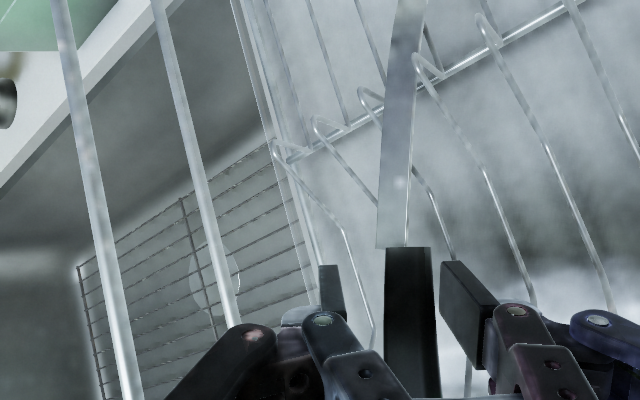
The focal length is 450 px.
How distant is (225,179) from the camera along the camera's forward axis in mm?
631

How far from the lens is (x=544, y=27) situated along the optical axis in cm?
18.8

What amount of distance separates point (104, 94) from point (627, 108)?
418 mm

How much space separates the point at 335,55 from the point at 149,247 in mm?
588

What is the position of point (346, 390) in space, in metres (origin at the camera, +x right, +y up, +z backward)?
(0.005, -0.037, -0.086)

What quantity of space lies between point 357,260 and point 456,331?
0.094 meters

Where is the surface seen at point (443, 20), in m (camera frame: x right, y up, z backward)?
(0.059, 0.085, -0.213)

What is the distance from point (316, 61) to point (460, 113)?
0.091m

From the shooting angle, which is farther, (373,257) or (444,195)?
(373,257)

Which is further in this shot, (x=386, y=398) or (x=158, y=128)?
(x=158, y=128)

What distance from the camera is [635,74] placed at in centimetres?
17.0

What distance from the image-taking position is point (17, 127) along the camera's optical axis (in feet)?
1.624

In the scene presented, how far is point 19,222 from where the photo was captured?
2.108 feet

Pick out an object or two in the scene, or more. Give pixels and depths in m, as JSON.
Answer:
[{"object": "silver wire dish rack", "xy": [440, 73], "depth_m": 0.175}]

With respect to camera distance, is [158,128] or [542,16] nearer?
[542,16]

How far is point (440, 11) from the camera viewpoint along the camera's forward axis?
0.214m

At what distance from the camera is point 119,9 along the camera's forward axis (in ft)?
1.238

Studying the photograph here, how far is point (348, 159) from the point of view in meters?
0.244
